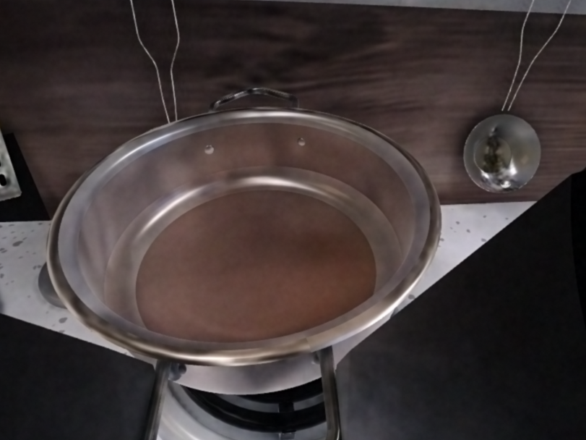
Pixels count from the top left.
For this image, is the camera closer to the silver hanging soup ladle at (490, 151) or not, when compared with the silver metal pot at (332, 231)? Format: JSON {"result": false}
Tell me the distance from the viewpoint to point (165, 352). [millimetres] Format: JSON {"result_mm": 72}
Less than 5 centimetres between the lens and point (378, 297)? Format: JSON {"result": false}
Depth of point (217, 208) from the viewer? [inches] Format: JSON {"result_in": 5.8}
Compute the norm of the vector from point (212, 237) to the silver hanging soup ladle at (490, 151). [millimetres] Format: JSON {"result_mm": 206}
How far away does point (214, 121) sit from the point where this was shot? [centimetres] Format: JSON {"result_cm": 14.0}
